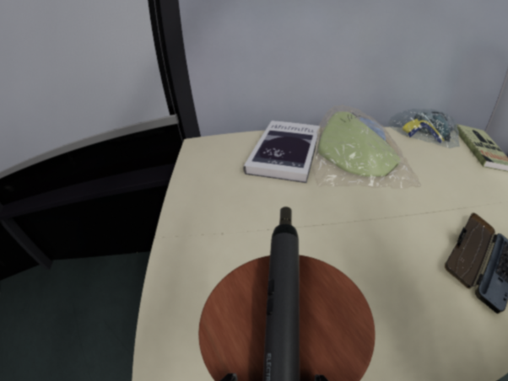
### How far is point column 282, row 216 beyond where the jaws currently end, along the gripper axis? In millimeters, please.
To be level with point column 282, row 216, the gripper must still advance 77 millimeters.

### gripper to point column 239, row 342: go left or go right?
To reach point column 239, row 342, the hand has to go left.

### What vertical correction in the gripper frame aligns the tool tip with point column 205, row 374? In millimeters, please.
The TCP, moving up or down in the end effector's frame to center on point column 205, row 374, needs to go 216 millimeters down.

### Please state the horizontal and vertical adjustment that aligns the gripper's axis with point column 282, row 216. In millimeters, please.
The sideways and vertical offset from the gripper's axis to point column 282, row 216 is 1 millimeter to the right and 51 millimeters up.

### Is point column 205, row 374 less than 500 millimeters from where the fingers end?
Yes.

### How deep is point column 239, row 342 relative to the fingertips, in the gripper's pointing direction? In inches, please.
The remaining forward travel before the fingers are even with point column 239, row 342 is 0.7 inches.

